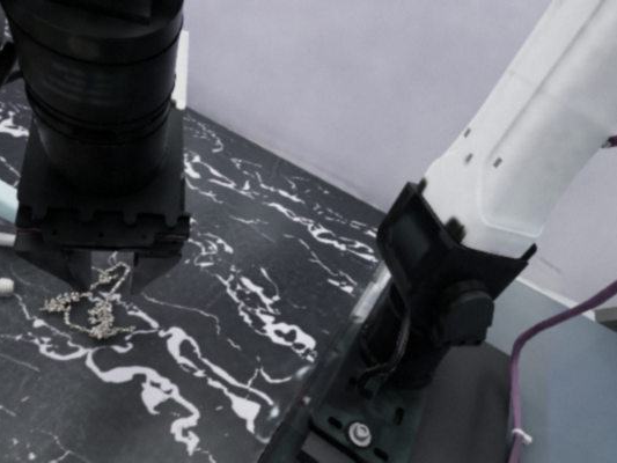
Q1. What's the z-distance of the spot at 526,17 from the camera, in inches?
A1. 16.9 inches

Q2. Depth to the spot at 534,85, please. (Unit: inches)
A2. 8.2 inches

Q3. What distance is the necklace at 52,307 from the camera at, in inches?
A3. 12.1 inches

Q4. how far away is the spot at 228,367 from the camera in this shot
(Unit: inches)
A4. 12.5 inches

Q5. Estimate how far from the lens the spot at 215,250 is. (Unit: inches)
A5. 16.3 inches

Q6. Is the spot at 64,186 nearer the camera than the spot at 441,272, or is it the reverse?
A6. the spot at 64,186

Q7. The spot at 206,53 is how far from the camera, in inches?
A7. 24.2 inches

